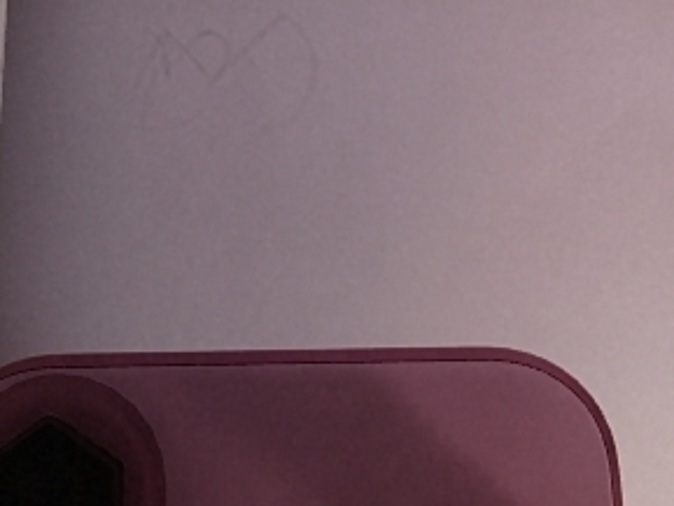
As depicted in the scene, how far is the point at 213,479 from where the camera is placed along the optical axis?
0.09 meters

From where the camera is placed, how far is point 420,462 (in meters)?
0.09

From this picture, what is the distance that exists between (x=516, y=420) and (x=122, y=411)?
0.132ft

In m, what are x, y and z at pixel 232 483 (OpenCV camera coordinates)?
(-0.011, 0.024, 0.088)

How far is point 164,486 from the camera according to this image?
0.09 metres

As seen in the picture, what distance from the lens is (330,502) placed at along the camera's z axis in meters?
0.09

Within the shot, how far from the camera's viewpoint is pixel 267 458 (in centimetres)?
8.9

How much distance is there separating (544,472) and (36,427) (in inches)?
2.03

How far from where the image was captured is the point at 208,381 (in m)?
0.09

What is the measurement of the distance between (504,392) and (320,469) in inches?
0.81

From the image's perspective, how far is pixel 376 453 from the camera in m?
0.09

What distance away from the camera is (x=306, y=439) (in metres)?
0.09

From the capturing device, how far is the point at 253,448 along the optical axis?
0.09 m

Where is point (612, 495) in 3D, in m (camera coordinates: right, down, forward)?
(0.027, 0.024, 0.090)

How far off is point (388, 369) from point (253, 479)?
0.059ft

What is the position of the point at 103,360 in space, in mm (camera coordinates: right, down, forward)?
(-25, 11, 89)
